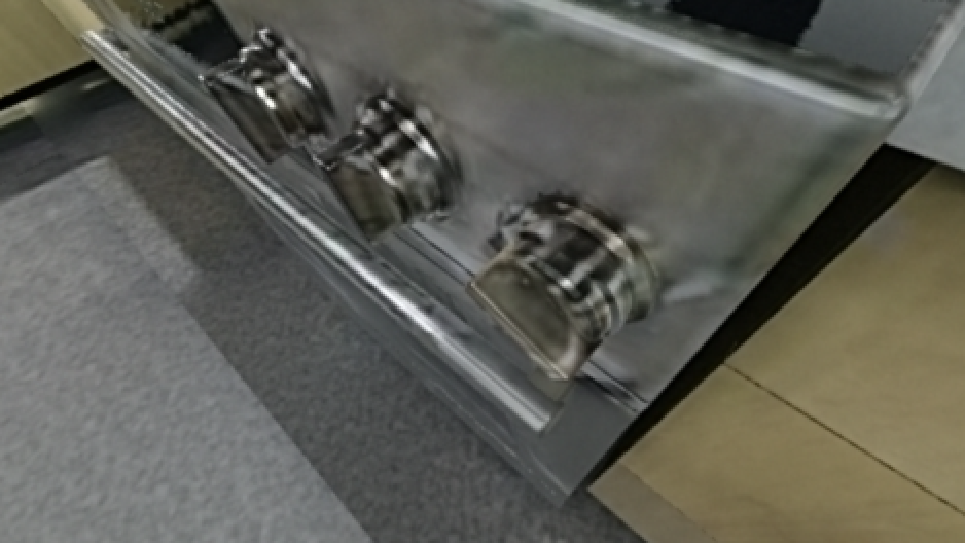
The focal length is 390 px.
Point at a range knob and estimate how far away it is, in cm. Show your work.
Location: (554, 262)
Endpoints: (510, 335), (622, 226)
Apparent size = √((622 - 510)² + (335 - 226)²) = 156 px
Physical size ≈ 4.2 cm
Depth = focal length · physical size / apparent size = 390 · 4.2 / 156 = 10.5 cm
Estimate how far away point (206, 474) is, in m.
0.881
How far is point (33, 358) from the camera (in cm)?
106.2
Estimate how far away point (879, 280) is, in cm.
13.6
